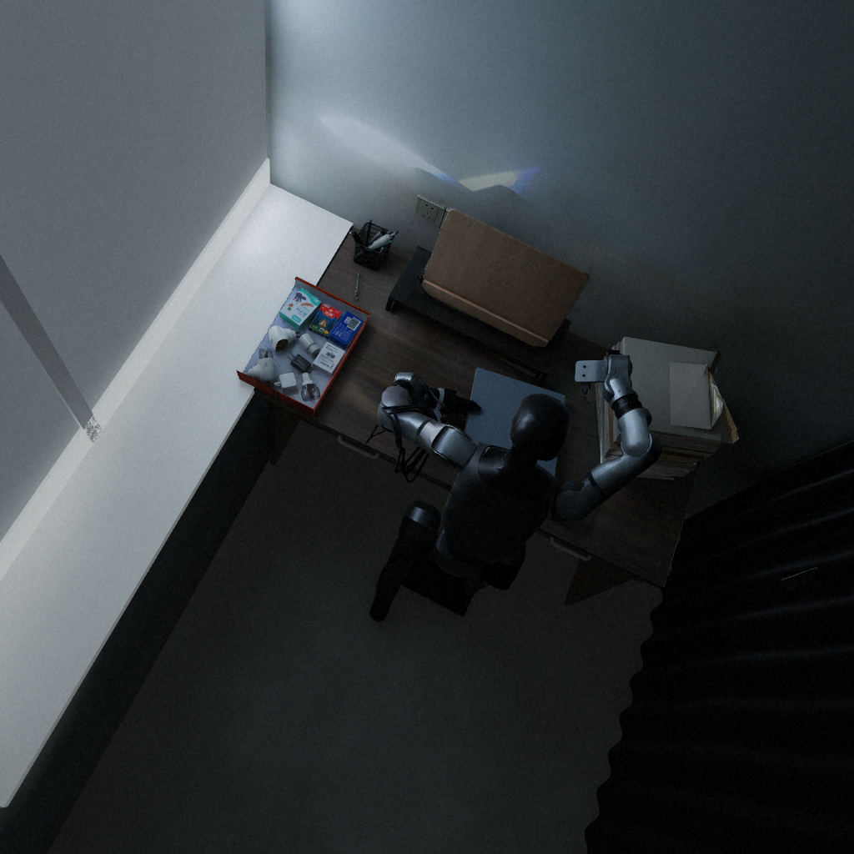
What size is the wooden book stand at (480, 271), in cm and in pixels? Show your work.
Physical size: about 37.3 cm
Opposite edges: (434, 248), (566, 314)
Apparent size = sqrt((566 - 434)^2 + (314 - 248)^2) = 148 px
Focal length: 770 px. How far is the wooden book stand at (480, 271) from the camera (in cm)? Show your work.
Distance from the camera = focal length * physical size / apparent size = 770 * 37.3 / 148 = 194.1 cm
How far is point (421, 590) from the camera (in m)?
2.566
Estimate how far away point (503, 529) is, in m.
1.661
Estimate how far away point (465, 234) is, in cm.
188.5
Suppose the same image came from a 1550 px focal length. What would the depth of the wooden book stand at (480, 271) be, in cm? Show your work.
Distance from the camera = focal length * physical size / apparent size = 1550 * 37.3 / 148 = 390.6 cm
